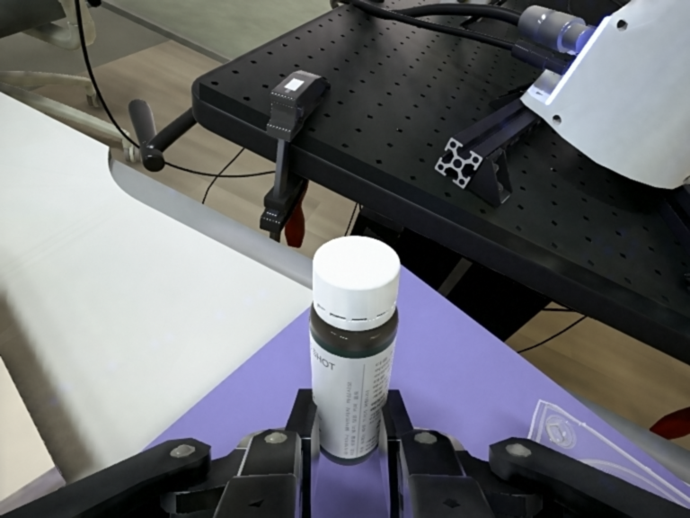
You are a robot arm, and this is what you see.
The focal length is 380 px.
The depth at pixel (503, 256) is 0.303 m.
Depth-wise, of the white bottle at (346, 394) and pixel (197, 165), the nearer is the white bottle at (346, 394).
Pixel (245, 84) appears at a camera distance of 0.322 m.
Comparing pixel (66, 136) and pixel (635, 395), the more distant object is pixel (635, 395).
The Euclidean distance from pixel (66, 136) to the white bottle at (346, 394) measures 0.337 m.
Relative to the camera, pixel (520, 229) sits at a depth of 0.295 m.
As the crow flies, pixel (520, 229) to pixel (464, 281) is 0.116 m.
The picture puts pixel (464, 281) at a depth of 0.401 m.
